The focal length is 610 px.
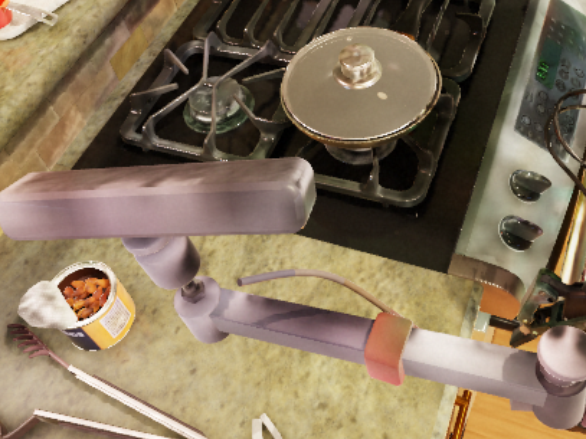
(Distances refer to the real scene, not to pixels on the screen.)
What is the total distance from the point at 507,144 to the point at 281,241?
0.33m

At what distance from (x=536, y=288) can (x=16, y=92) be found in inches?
25.01

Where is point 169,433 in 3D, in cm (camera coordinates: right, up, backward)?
(-13.0, -22.5, -64.0)

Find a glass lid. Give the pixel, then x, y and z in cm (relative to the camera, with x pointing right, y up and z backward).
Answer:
(347,74), at (6.6, 17.7, -73.4)

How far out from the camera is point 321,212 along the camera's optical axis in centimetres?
77.9

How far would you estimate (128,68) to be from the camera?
3.308 ft

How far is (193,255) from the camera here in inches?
13.86

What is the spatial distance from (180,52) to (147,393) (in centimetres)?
55.3

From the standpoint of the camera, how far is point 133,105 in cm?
89.7

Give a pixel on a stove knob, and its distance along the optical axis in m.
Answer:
[510,232], 0.735 m

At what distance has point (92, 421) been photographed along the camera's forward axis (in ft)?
2.08

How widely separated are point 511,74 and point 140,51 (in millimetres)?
600

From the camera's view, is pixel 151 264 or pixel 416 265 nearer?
pixel 151 264

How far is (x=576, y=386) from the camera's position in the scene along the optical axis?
1.032 feet

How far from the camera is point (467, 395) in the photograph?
74.9 cm

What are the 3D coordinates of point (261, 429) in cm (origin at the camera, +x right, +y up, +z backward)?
(-3.3, -21.4, -62.5)

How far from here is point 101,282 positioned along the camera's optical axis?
709 millimetres

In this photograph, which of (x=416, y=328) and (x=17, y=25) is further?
(x=17, y=25)
